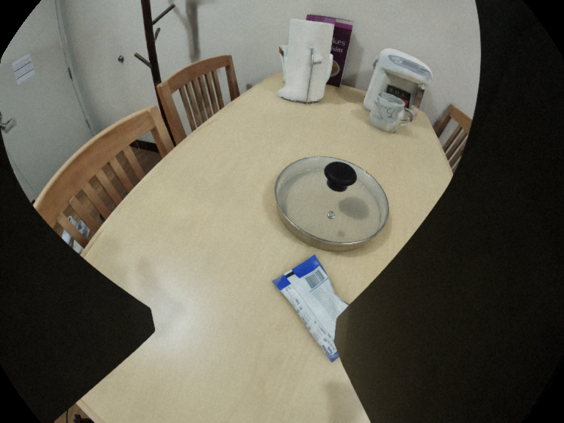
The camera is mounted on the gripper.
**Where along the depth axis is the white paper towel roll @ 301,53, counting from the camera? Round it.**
56cm.

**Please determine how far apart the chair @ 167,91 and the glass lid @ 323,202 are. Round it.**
63cm.

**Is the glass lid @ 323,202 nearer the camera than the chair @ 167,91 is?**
Yes.

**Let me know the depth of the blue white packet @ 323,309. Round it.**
25cm.

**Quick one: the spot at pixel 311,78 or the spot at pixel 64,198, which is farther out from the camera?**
The spot at pixel 311,78.

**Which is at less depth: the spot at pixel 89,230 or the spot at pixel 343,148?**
The spot at pixel 343,148.

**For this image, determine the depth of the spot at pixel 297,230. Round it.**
33cm.

